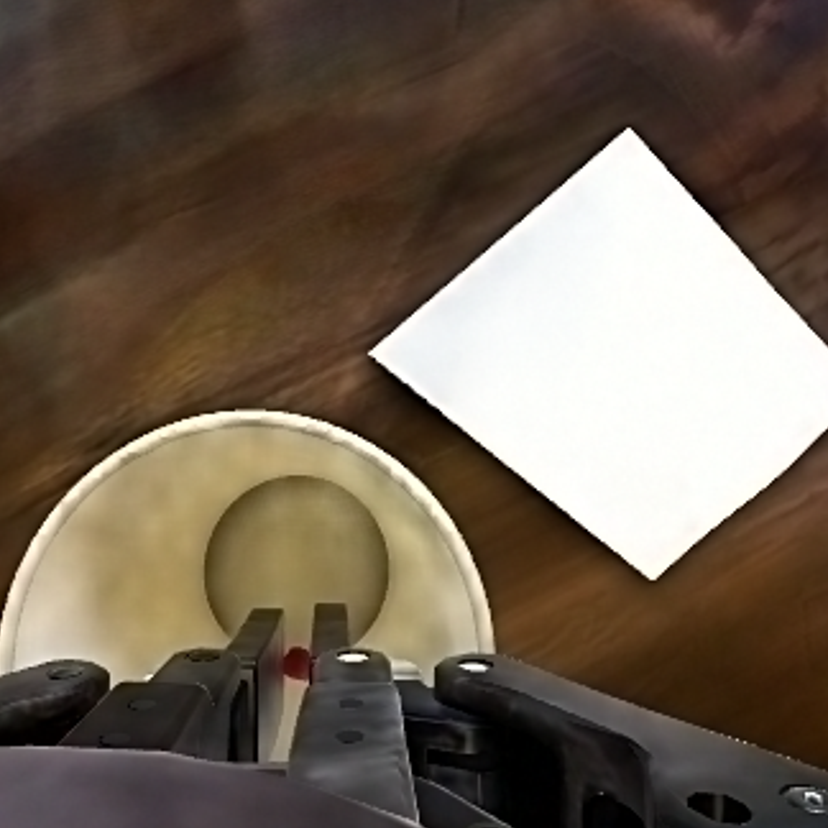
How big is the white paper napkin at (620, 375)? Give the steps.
Real span ≈ 12.2 cm
Opposite edges: (498, 240), (738, 506)
Span in pixels = sqrt((738 - 498)^2 + (506 - 240)^2) = 358 px
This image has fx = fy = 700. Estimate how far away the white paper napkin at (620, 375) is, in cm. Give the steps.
Depth = focal length * real span / span in pixels = 700 * 12.2 / 358 = 23.9 cm
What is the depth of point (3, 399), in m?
0.243
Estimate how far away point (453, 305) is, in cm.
24.7
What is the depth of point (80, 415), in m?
0.243
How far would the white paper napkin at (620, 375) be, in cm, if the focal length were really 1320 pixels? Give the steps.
Depth = focal length * real span / span in pixels = 1320 * 12.2 / 358 = 45.0 cm
